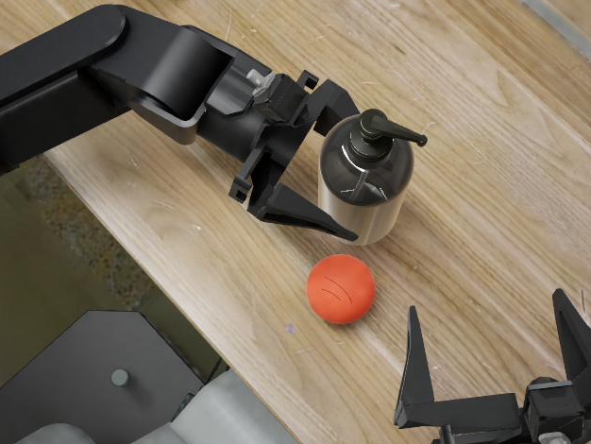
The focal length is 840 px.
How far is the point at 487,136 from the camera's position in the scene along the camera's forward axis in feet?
2.665

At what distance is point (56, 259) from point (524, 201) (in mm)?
1124

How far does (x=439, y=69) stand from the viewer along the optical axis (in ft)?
2.724

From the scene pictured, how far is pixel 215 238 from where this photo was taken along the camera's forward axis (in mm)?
787

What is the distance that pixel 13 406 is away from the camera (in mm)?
1364

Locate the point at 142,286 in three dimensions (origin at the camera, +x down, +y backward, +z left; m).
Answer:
(0.129, -1.657, 0.305)

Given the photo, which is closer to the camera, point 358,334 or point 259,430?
point 358,334

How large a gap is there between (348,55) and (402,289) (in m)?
0.241

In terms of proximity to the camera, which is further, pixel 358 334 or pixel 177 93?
pixel 358 334

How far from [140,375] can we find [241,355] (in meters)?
0.665

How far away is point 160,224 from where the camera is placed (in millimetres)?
791

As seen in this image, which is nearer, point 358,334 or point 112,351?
point 358,334

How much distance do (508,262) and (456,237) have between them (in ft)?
0.173

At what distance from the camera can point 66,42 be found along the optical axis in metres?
0.634

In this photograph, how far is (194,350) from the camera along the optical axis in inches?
64.00

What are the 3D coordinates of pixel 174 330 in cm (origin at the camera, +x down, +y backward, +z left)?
(21.2, -163.6, 23.8)

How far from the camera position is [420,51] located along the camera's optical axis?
2.740 ft
